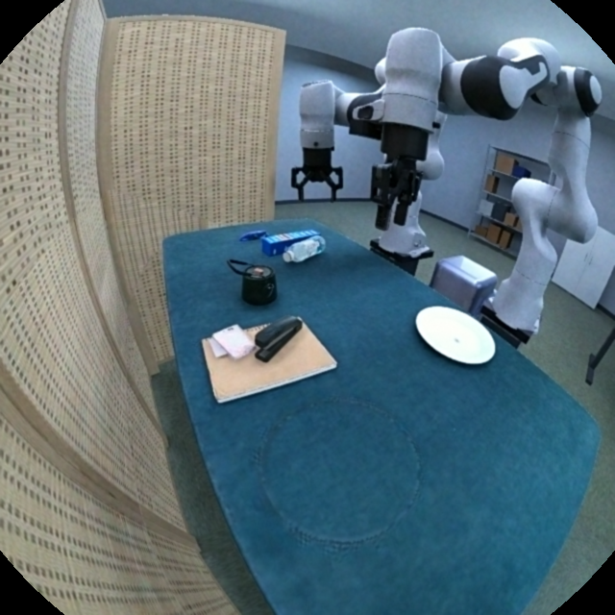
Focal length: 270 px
> Is the dark green kettle seen at (254,296) nearer to the camera than the clear water bottle seen at (314,246), or the other way round?
the dark green kettle
> Is the black stapler seen at (278,340) nearer to the camera than pixel (320,468), or the other way round?
pixel (320,468)
> Is the white round plate seen at (434,326) nearer to the camera than the brown notebook seen at (236,384), or the other way round?
the brown notebook
> Is pixel (373,604) nearer to the camera than pixel (504,505), or the other way round?
pixel (373,604)
> Is pixel (105,388) nearer to the camera than pixel (249,541), or the other way round?
pixel (249,541)
